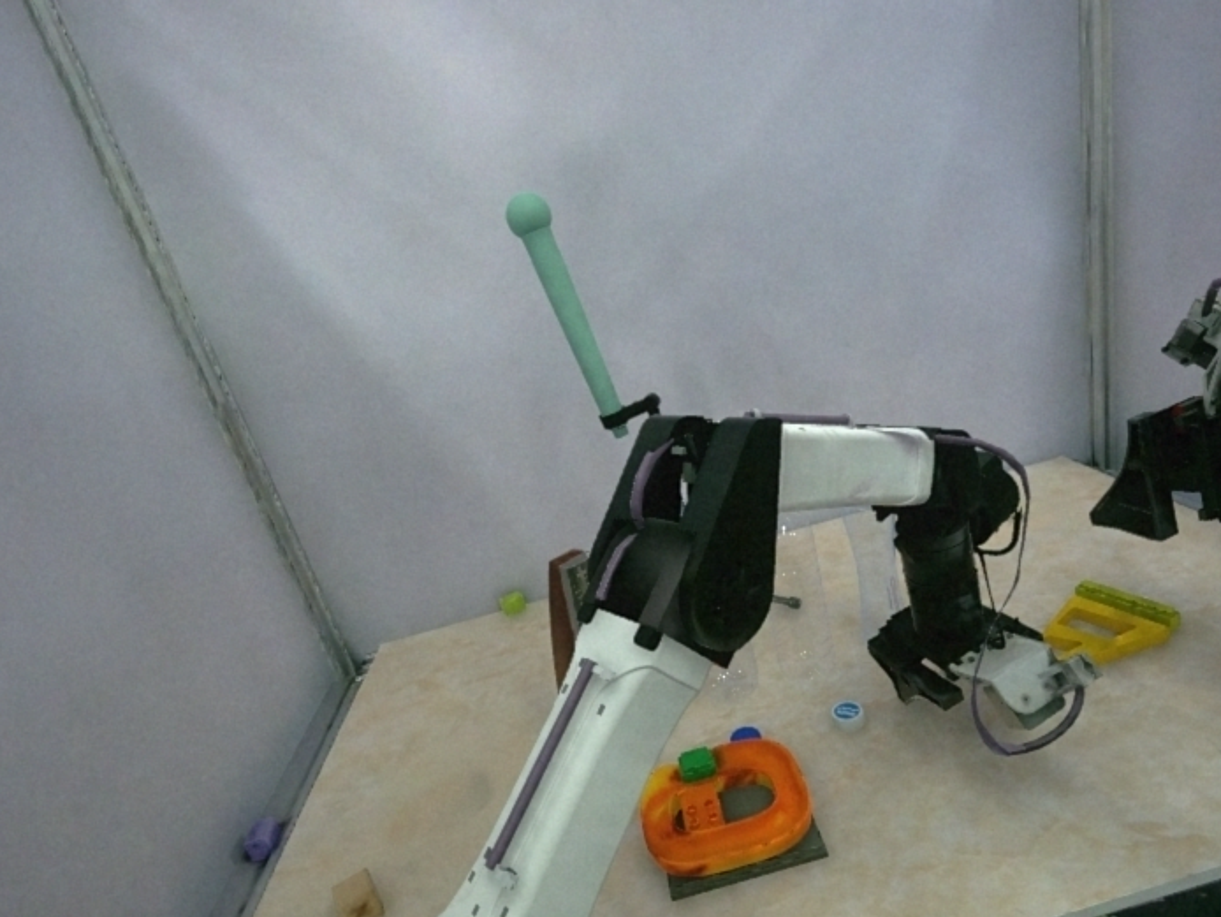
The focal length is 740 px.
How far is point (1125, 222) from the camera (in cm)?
101.1
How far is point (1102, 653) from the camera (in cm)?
69.8
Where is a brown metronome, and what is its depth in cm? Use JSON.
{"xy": [560, 645], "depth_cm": 75.9}
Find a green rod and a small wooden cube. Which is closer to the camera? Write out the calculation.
Green rod: at (556, 278), depth ≈ 78.0 cm
Small wooden cube: at (354, 909), depth ≈ 61.1 cm
Compare the depths: 61.1 < 78.0
Closer to the camera: small wooden cube
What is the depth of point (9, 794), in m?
0.530
